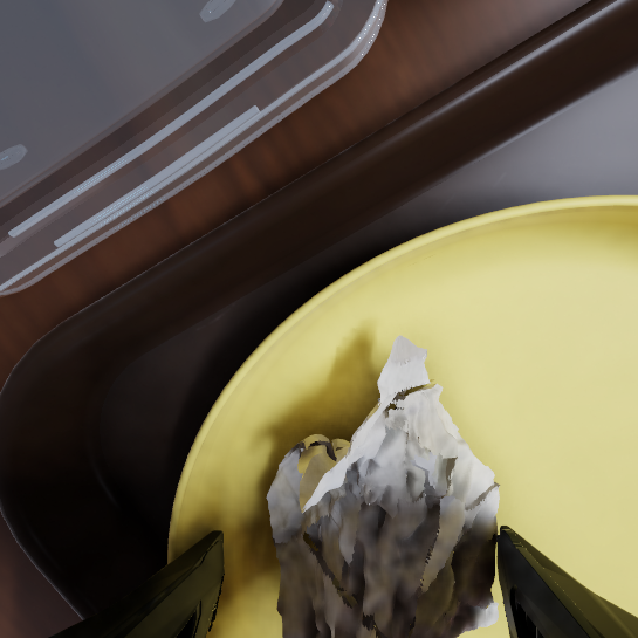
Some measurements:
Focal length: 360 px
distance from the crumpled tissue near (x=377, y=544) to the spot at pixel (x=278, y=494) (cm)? 2.7 centimeters
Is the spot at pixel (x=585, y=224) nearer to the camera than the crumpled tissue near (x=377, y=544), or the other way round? the spot at pixel (x=585, y=224)
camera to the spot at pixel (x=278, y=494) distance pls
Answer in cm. 10.4 centimeters
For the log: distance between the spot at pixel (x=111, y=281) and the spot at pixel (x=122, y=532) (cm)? 7.4 centimeters
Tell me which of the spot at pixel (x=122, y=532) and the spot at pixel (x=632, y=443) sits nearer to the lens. the spot at pixel (x=632, y=443)
